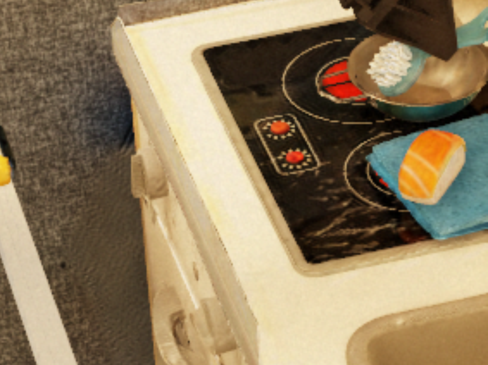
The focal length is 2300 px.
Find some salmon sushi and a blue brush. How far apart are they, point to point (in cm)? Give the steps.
Salmon sushi: pixel (426, 159), depth ≈ 147.2 cm
Blue brush: pixel (397, 73), depth ≈ 155.5 cm
Offset across the image ≈ 5.9 cm
Depth offset = 155.5 - 147.2 = 8.3 cm
Total distance = √(offset across the image² + depth offset²) = √(5.9² + 8.3²) = 10.2 cm
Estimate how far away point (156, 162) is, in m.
1.640
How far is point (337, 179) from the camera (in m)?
1.520
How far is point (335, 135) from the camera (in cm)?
156.1
